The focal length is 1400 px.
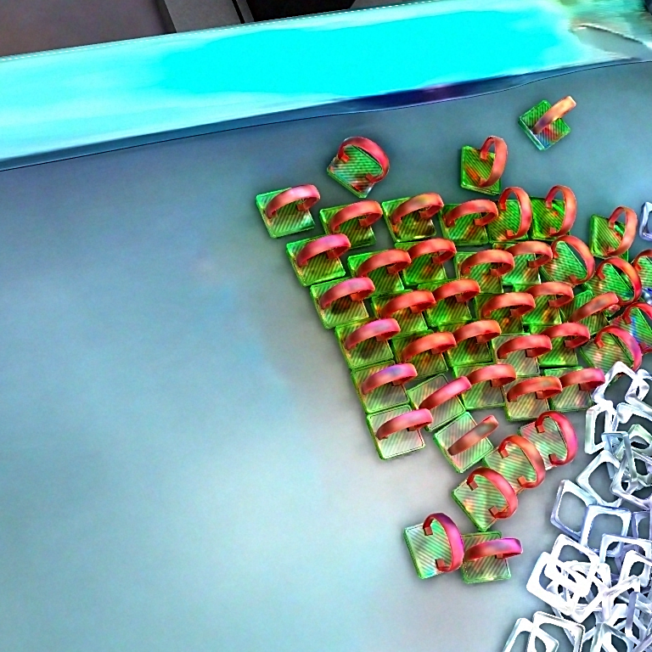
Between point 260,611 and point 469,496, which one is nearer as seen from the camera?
point 260,611

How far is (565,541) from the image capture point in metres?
1.221

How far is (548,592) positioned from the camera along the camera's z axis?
1202 mm

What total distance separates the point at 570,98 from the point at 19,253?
0.569 m

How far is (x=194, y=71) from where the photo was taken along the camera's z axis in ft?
4.177

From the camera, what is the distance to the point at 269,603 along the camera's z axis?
111.2 centimetres

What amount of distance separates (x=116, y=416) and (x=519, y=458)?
363 millimetres

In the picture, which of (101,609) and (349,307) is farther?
(349,307)

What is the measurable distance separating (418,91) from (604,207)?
8.75 inches

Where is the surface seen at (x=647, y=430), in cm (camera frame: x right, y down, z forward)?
(30.3, 9.9, 131.9)

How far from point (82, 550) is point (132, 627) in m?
0.070

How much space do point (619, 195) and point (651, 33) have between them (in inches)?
8.65

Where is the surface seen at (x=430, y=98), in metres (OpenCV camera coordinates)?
(0.102, -0.222, 1.367)

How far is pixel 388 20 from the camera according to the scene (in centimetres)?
138.4

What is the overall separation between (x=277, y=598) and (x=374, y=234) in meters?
0.355

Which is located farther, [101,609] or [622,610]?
[622,610]

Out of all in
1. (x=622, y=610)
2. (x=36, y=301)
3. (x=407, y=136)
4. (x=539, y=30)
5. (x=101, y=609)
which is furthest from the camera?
(x=539, y=30)

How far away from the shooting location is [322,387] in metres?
1.204

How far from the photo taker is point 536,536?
1229mm

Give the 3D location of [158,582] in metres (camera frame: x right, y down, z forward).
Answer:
(-0.130, 0.199, 1.083)

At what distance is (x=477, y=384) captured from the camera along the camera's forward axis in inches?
49.43

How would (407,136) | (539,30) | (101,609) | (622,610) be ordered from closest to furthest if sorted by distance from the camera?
1. (101,609)
2. (622,610)
3. (407,136)
4. (539,30)

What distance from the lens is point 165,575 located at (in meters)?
1.088
